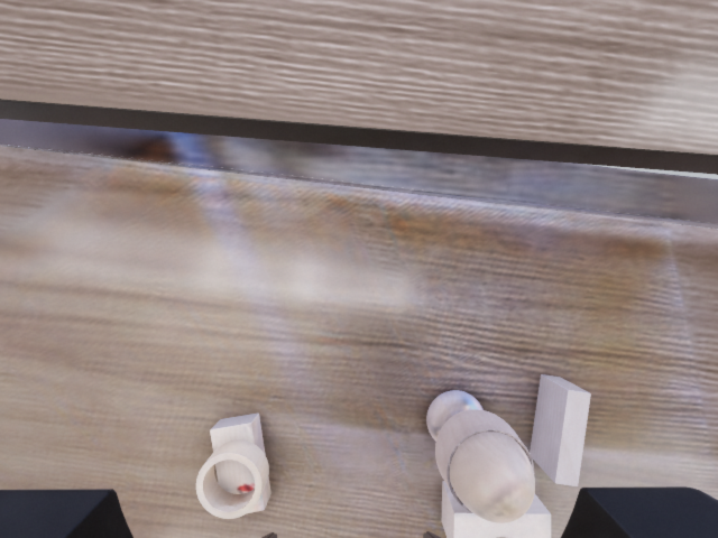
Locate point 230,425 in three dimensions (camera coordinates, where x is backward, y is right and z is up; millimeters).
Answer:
(-203, -88, -108)

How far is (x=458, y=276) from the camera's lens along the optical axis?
218 millimetres

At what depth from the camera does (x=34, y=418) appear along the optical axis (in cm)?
21.7

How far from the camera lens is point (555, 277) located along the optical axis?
0.218m

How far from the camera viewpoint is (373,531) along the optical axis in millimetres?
216

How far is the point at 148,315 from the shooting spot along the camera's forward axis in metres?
0.217

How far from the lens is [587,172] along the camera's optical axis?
21.1 centimetres

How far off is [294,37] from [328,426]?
225 millimetres

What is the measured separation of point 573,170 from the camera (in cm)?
21.1

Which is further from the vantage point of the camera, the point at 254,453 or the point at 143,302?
the point at 143,302

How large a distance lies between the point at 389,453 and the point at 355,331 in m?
0.093

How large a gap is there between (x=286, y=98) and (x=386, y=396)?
19.9 cm

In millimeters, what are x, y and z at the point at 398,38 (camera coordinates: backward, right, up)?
(-84, 11, 65)

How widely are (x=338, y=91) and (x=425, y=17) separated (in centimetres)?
3.3

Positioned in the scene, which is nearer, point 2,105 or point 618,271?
point 2,105

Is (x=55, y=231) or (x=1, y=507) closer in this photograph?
(x=1, y=507)

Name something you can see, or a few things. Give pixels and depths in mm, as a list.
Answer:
- wooden egg cup (452, 423): 172 mm
- wooden flat block (554, 410): 197 mm
- wooden rectangular block (249, 428): 201 mm

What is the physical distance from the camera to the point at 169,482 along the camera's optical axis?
0.216 meters
